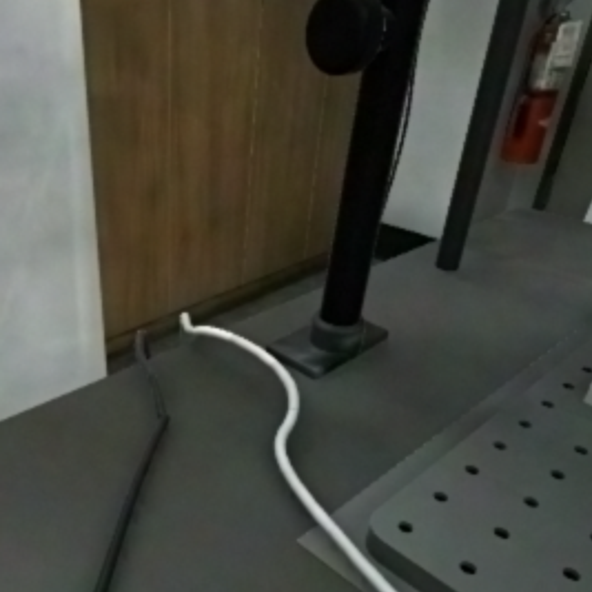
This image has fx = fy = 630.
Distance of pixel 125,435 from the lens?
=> about 0.29 metres
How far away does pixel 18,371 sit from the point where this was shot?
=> about 1.22 metres
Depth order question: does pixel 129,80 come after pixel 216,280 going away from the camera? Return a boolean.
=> false
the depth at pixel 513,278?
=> about 0.51 metres
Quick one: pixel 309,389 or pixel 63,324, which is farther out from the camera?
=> pixel 63,324
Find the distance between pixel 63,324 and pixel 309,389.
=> about 1.06 metres
